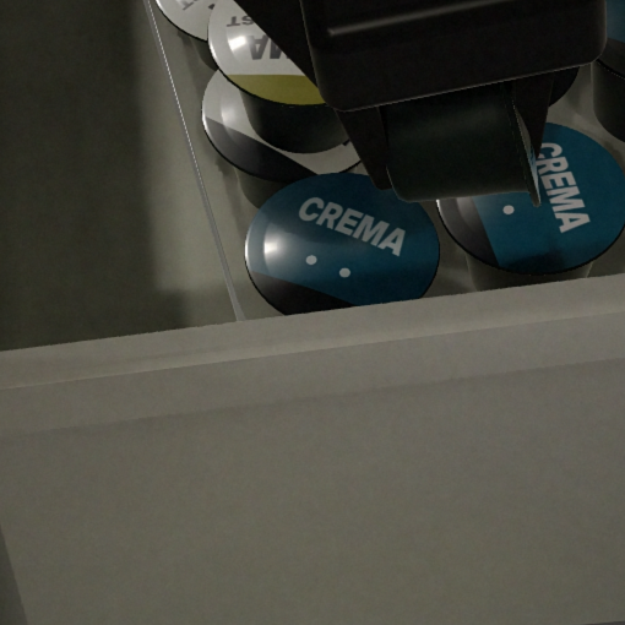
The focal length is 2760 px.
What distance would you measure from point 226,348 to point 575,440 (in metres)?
0.074

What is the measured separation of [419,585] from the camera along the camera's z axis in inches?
20.07

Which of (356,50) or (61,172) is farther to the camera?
(61,172)

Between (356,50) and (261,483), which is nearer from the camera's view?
(356,50)

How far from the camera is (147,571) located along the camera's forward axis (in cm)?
49.0

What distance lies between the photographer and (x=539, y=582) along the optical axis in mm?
515

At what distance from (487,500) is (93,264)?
134 mm

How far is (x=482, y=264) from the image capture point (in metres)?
0.555

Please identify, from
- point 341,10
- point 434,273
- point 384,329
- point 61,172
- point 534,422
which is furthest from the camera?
point 61,172

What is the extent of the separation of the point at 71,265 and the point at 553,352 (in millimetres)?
179

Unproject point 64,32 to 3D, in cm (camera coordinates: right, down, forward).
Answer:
(-5.6, -6.3, 61.9)

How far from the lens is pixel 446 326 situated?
419 millimetres

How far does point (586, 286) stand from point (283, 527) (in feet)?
0.281

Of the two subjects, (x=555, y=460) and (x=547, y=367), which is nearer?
(x=547, y=367)

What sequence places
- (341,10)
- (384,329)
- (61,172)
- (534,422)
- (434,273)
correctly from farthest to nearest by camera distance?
(61,172), (434,273), (534,422), (384,329), (341,10)

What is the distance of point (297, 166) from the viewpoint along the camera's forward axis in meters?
0.564

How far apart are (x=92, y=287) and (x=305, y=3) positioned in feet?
0.672

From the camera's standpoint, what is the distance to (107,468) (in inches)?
17.77

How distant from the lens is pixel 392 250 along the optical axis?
54.8 cm

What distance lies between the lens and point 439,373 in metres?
0.428

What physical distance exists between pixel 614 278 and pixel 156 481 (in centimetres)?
8.7

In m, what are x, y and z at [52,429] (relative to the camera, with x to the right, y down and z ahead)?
(-0.041, 0.018, 0.437)

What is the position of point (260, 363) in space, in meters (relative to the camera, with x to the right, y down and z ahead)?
(-0.008, 0.008, 0.420)
